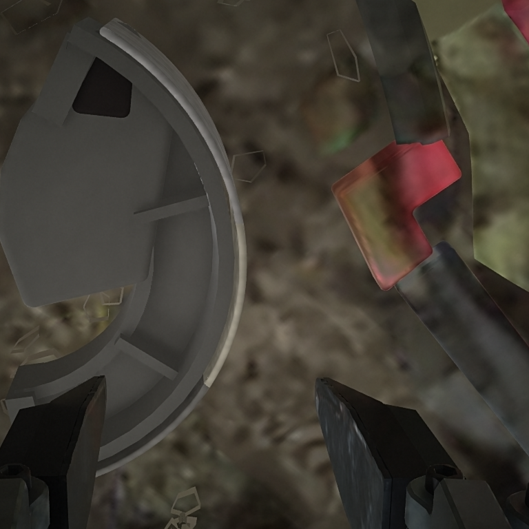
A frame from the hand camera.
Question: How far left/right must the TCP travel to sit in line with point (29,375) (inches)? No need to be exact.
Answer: The off-center distance of point (29,375) from the gripper centerline is 2 in to the left.

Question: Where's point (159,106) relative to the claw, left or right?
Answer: Aligning the TCP with point (159,106) requires a shift to the left.

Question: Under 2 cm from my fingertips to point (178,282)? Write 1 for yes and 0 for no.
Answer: 0

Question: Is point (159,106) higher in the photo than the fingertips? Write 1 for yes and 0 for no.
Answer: 1.

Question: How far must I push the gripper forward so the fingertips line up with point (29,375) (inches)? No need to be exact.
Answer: The gripper's remaining advance to be level with point (29,375) is 2 in.

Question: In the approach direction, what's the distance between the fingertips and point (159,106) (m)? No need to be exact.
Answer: The along-axis distance from the fingertips to point (159,106) works out to 0.02 m.

